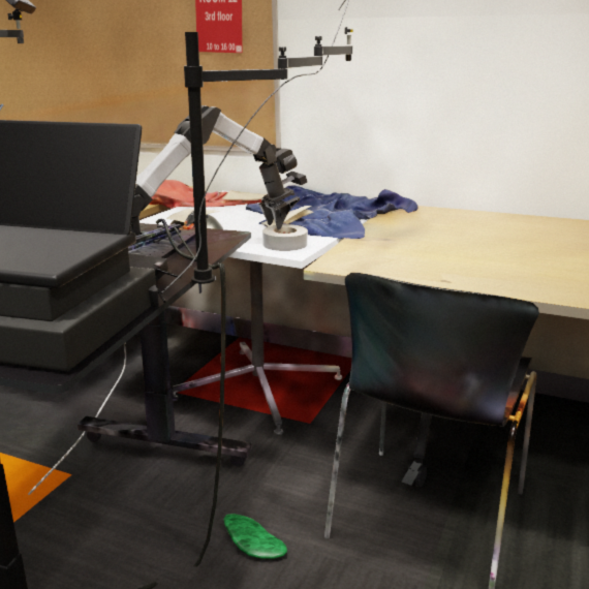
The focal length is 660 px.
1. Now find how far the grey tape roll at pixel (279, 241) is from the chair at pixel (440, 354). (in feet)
I get 2.3 ft.
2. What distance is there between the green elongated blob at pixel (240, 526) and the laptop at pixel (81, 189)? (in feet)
Around 3.5 ft, point to point.
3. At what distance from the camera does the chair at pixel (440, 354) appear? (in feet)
Maybe 5.2 ft.
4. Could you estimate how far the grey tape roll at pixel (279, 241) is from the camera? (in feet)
About 6.9 ft from the camera.
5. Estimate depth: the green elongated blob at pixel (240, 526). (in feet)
Estimated at 6.3 ft.
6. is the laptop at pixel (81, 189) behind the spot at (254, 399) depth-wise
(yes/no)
no
